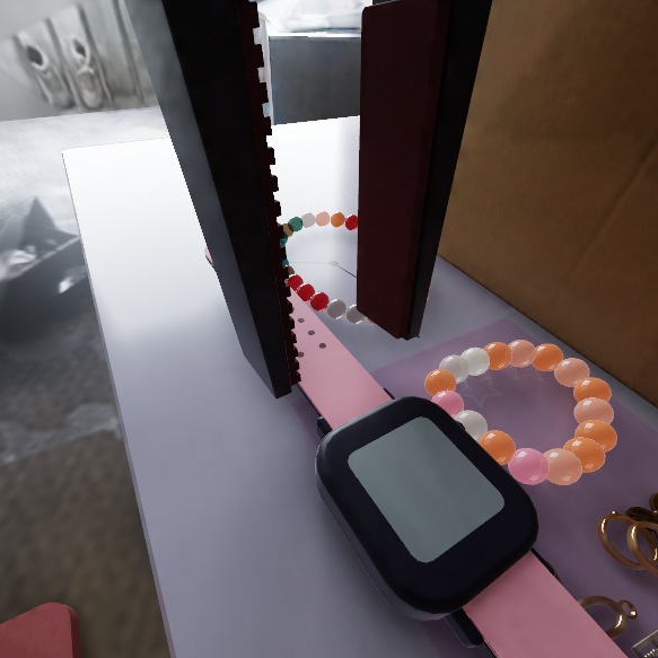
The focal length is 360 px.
- Report the depth value at the spot at pixel <353, 418>.
- 0.093 metres
- How much is the distance from the spot at pixel <447, 529> to the spot at pixel <371, 252>?
- 0.072 metres
- If you measured from the camera, would the spot at pixel <447, 529> or the spot at pixel <371, 252> be closer?
- the spot at pixel <447, 529>
- What distance is the spot at pixel <523, 28> from the camera at?
- 0.125 metres
- How big is the depth gap between the spot at pixel <641, 243> and the spot at pixel <441, 547>?
- 0.043 metres
- please estimate depth for the spot at pixel <604, 164>
- 0.114 metres
- What's the 3D distance the spot at pixel <604, 164> to the spot at pixel <441, 547>?
- 0.115 metres
